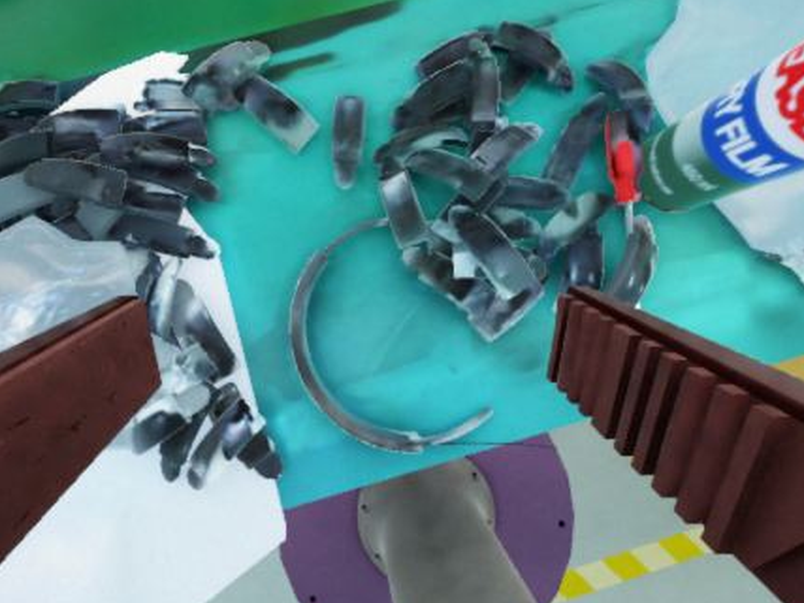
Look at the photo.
the dark curved strip near <93, 179> how wide
[centimetres] Answer: About 2.5 centimetres, judging by the image.
Distance of the grey headphone headband near <315, 262> from the lens (centimetres)? Answer: Somewhere near 25.5 centimetres.
How big is the dark curved strip near <93, 179> along its longest side (centimetres)? Answer: Somewhere around 7.0 centimetres.
What's the distance to the dark curved strip near <93, 179> from the camera position (centimetres)? Answer: Around 24.2 centimetres.
